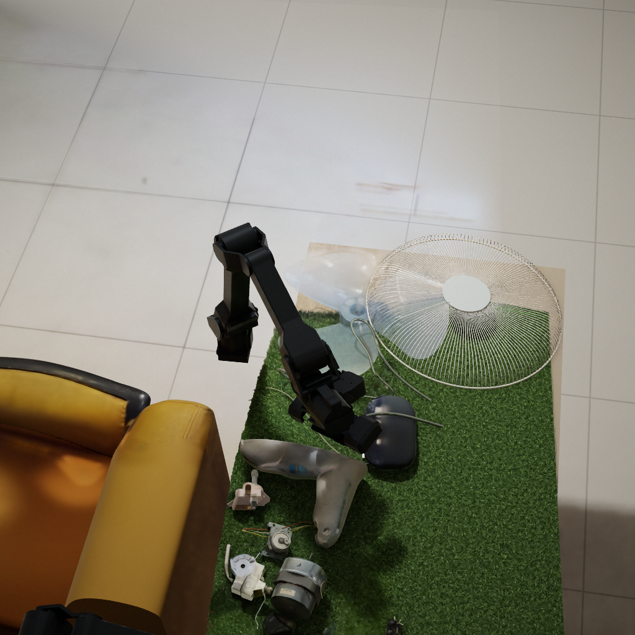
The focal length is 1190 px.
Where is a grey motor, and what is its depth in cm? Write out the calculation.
Pixel: (301, 576)
Opposite edges: (284, 614), (313, 562)
Apparent size = √((313 − 284)² + (614 − 562)²) = 60 px
Actual size ≈ 10.6 cm
Distance from the camera = focal length × actual size ÷ apparent size = 1190 × 10.6 ÷ 60 = 210.2 cm
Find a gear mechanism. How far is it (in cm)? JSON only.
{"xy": [280, 542], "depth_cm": 212.1}
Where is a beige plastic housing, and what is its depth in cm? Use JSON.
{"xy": [247, 497], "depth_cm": 219.3}
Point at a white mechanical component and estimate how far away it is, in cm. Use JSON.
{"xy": [245, 587], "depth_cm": 206.7}
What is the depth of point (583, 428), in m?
3.16
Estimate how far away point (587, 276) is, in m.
3.49
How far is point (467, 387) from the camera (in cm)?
234.3
